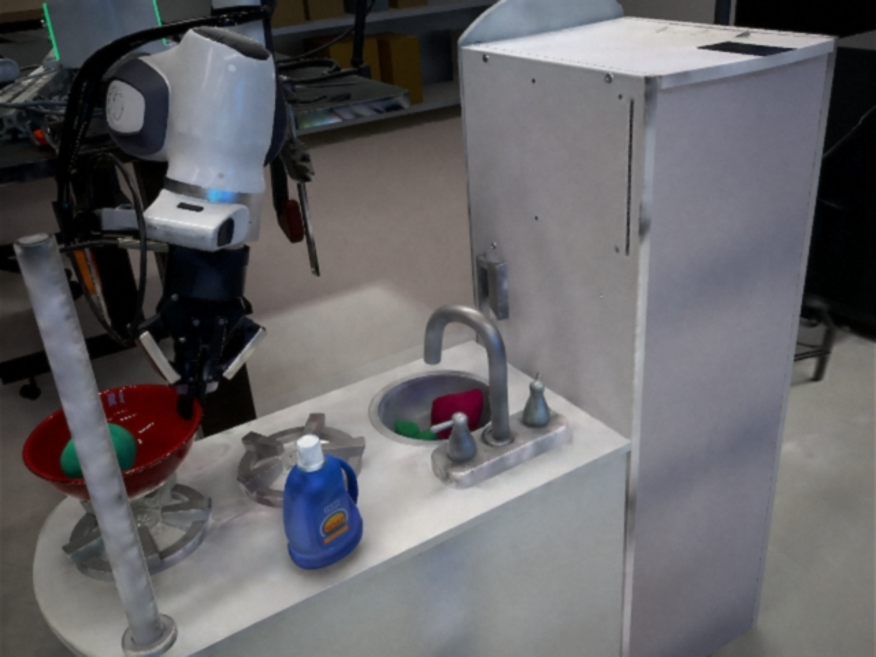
How far do you reckon the blue bottle at pixel column 312, row 504 is from the toy tap knob at pixel column 457, row 440? Roughly is fine.
18 cm.

Work out how far the toy tap spout is from the camera's viewpoint. Roughly is fine.
87 cm.

Width of the blue bottle at pixel column 312, row 504 please. Roughly is fine.
7 cm.

What's the camera's distance to the toy tap knob at pixel column 457, row 440? Roughly is fine.
85 cm.

